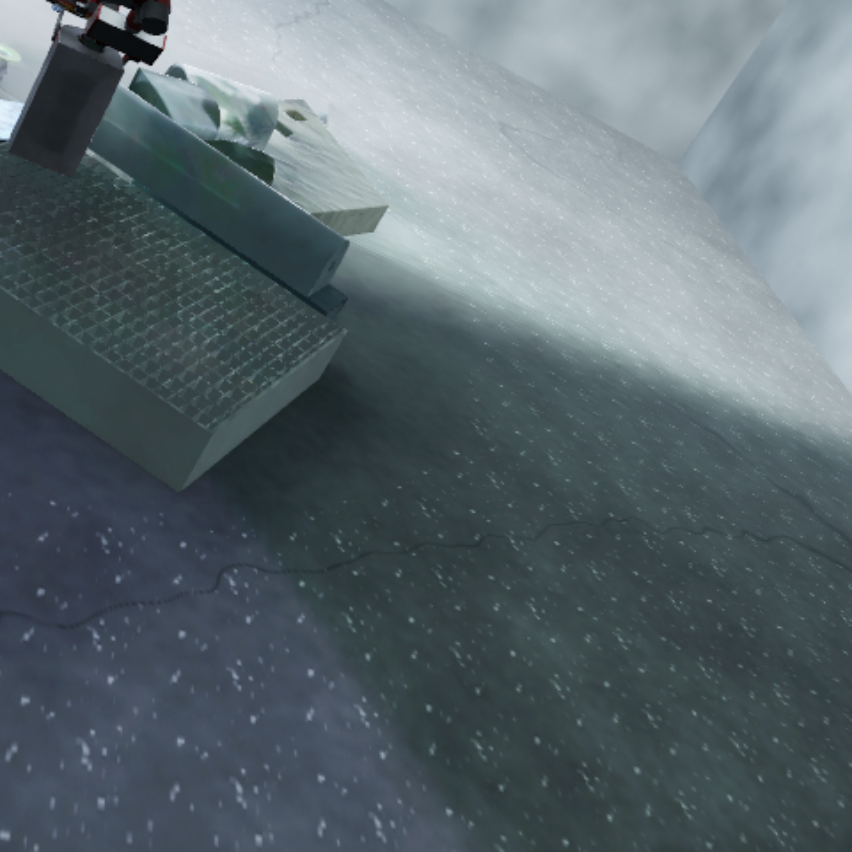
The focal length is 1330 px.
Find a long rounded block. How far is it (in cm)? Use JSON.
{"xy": [240, 215], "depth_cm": 334.5}
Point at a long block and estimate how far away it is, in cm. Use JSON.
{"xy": [332, 302], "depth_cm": 343.4}
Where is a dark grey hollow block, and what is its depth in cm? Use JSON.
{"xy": [66, 114], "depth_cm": 305.7}
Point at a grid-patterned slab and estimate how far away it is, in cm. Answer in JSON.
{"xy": [121, 295], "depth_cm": 289.5}
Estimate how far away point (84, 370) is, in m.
2.660
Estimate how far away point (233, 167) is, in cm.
337.1
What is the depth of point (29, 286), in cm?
273.0
